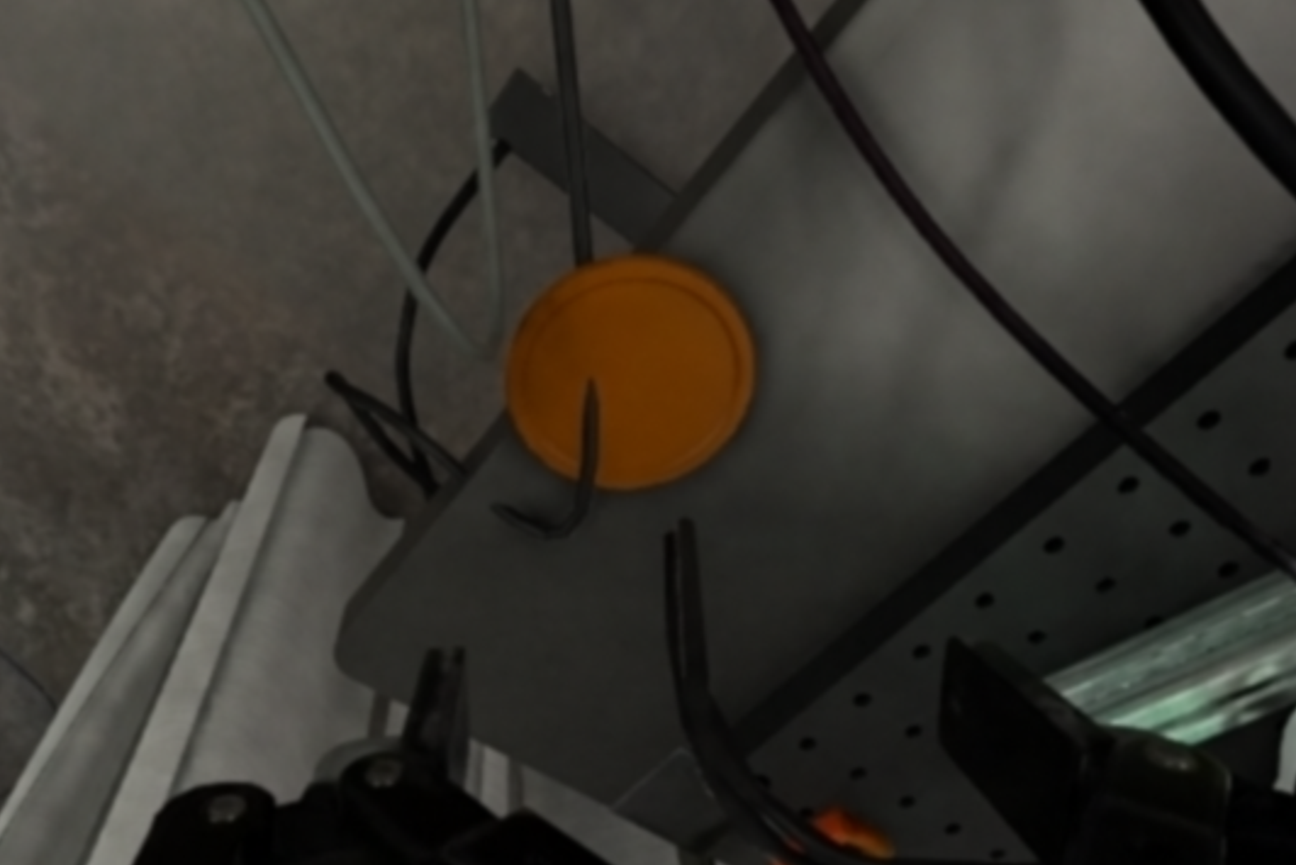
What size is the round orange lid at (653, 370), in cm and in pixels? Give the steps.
Real span ≈ 6.8 cm
Opposite edges: (504, 370), (754, 370)
Span in pixels = 754 - 504 = 250 px
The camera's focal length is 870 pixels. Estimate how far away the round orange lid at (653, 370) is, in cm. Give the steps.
Distance = focal length × real span / span in pixels = 870 × 6.8 / 250 = 23.7 cm
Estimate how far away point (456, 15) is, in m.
0.947
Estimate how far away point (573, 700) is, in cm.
30.9
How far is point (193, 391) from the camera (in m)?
1.164
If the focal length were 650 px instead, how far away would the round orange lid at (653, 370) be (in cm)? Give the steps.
Distance = focal length × real span / span in pixels = 650 × 6.8 / 250 = 17.7 cm
